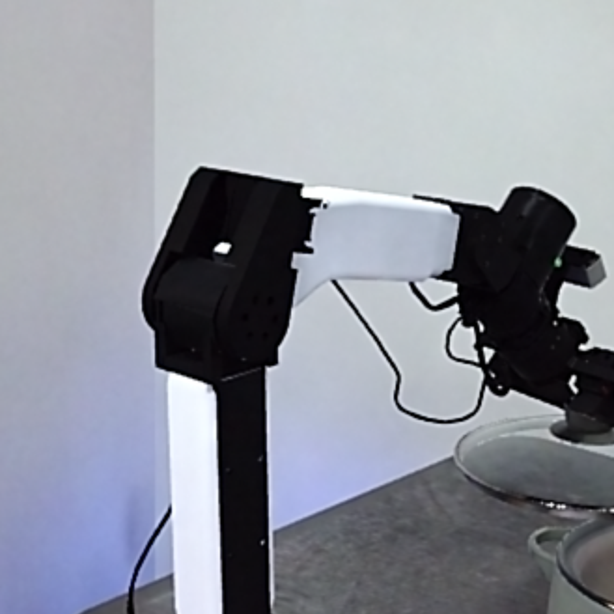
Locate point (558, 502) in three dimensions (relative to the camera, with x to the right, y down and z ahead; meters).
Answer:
(0.203, 0.157, 1.191)

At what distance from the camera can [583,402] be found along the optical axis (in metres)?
1.210

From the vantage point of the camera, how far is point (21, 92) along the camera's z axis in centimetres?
205.9

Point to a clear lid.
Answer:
(588, 460)

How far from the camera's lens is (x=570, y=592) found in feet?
3.784

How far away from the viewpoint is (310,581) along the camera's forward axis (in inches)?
57.64

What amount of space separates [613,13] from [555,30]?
81 millimetres

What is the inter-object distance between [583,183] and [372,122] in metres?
0.332

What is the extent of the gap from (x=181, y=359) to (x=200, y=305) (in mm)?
47

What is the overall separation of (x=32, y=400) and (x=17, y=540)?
212 mm

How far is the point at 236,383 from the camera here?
957 millimetres

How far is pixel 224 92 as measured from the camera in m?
2.155

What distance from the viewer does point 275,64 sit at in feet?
6.828

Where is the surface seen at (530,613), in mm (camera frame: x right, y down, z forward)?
(212, 289, 1404)

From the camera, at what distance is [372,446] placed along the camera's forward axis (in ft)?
6.849
